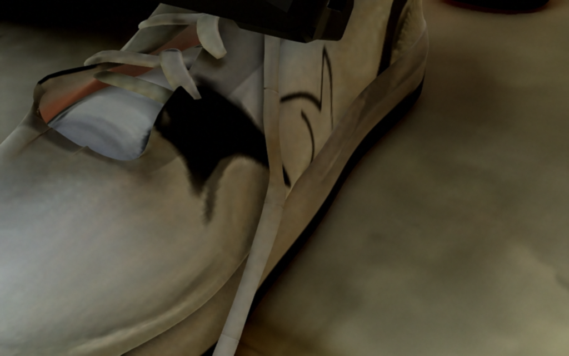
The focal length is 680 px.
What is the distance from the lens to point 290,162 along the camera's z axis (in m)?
0.228

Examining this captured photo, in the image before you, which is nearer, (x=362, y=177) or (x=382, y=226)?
(x=382, y=226)

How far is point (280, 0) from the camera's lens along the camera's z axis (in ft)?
0.503

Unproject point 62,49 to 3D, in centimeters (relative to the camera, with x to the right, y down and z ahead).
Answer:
(-13.1, -7.6, 40.2)

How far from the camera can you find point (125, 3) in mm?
458

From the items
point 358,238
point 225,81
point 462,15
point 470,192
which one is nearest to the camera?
point 225,81

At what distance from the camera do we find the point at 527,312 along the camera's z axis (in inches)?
9.36

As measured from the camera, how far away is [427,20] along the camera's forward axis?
1.436ft

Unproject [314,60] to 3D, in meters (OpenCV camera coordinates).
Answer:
(0.011, -0.042, 0.244)

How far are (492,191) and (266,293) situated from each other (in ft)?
0.373

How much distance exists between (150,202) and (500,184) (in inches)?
6.74

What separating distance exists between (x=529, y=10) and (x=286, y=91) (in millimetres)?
286

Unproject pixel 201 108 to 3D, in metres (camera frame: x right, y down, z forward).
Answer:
(-0.025, -0.021, 0.205)

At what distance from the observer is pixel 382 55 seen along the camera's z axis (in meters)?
0.296

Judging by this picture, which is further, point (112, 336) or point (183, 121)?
point (183, 121)

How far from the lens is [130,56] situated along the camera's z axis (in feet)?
0.728

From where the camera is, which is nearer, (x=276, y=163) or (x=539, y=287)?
(x=276, y=163)

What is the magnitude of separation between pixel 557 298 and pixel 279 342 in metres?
0.101

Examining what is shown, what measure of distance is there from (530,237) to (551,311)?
39 millimetres

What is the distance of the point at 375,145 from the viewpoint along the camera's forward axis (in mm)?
322

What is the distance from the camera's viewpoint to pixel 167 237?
0.187m

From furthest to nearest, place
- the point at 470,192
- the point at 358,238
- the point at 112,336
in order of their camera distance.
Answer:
the point at 470,192 → the point at 358,238 → the point at 112,336
